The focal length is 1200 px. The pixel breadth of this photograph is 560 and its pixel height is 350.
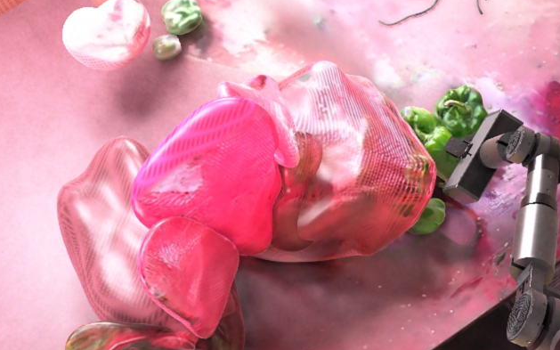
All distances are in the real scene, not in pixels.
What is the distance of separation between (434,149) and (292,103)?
10.34 inches

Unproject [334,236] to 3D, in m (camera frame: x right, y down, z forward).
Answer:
(0.090, 0.101, 1.980)

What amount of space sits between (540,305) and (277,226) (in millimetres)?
522

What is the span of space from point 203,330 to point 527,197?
21.50 inches

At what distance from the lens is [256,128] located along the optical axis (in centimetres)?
187.4

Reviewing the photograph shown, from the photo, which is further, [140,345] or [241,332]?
[241,332]

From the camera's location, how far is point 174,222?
184.3 cm

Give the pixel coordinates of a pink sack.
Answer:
(174,199)

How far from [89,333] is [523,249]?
666mm

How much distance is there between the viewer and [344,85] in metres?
2.019

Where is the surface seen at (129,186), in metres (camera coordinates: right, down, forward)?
(-0.249, 0.019, 1.989)

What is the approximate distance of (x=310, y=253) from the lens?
203.0 centimetres

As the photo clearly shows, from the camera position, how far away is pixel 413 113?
2100 mm

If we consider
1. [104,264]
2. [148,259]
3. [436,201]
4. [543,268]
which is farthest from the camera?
[436,201]

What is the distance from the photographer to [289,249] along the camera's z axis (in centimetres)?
196.0

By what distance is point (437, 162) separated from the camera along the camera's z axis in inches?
81.40

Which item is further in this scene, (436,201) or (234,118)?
(436,201)

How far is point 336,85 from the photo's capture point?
2.012m
